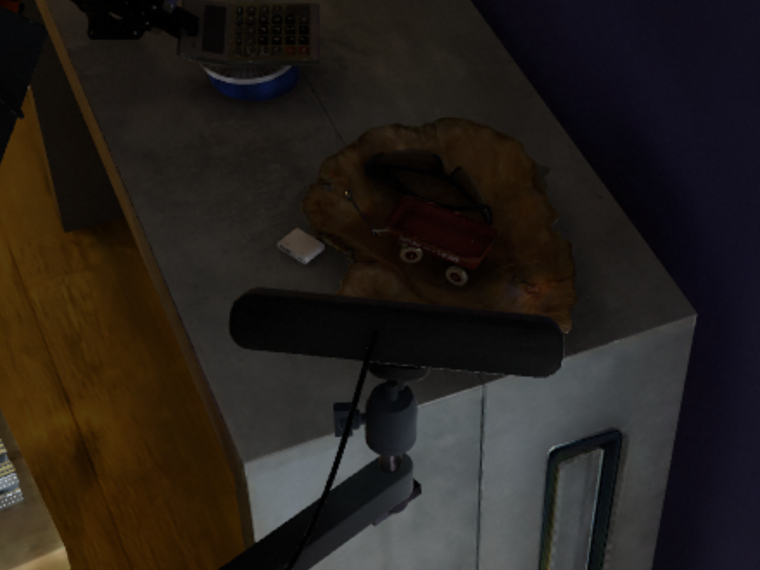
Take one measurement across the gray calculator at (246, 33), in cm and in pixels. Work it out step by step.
Real size ≈ 14.5 cm
Opposite edges: (177, 30), (319, 38)
Size in the image = sqrt((319 - 177)^2 + (38 - 30)^2) = 142 px
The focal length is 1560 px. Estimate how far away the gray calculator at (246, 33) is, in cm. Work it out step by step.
Depth = focal length * real size / size in the image = 1560 * 14.5 / 142 = 159.3 cm
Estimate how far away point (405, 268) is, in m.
1.471
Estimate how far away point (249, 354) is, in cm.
140.3
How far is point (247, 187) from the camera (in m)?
1.556
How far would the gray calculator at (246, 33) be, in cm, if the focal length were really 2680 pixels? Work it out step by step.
Depth = focal length * real size / size in the image = 2680 * 14.5 / 142 = 273.7 cm
